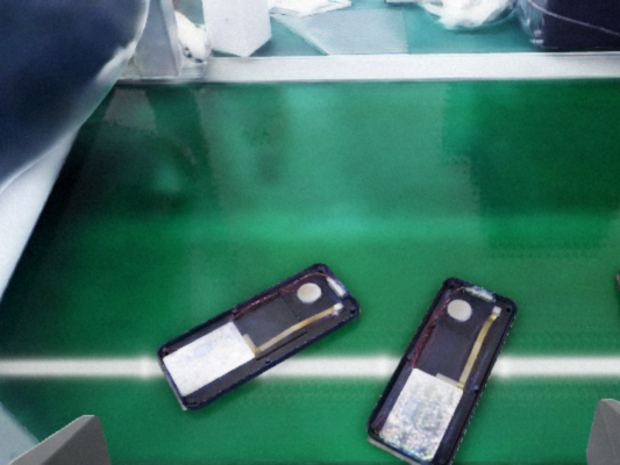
Input: Tell me the distance between the camera and the surface at (262, 31).
Output: approximately 0.665 m
Input: What's the 3D distance the surface at (71, 195) to the surface at (262, 31)?
Output: approximately 0.271 m
Input: For this image, is the camera closer to the surface at (447, 322) or not, when compared with the surface at (251, 245)?
Output: yes
Input: Could you estimate how far the opened phone housing at (474, 322) is from the camera?
Output: approximately 0.425 m
Input: Distance of the surface at (537, 2) from the lens?
Output: approximately 0.642 m
Input: What's the spatial distance between the surface at (205, 391) and the opened phone housing at (474, 322)?
Output: approximately 0.188 m
Input: Measure the straight-line distance from the surface at (537, 2) to the surface at (447, 322).
Output: approximately 0.402 m
Input: Under 0.73 m from the camera, the surface at (205, 391)?
Output: yes
